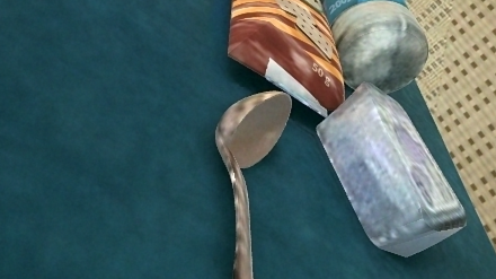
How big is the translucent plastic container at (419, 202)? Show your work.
Physical size ≈ 9.5 cm
Edges: (343, 102), (430, 247)
Apparent size = sqrt((430 - 343)^2 + (247 - 102)^2) = 169 px
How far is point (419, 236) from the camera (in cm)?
25.6
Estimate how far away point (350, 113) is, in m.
0.31
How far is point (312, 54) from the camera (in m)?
0.31
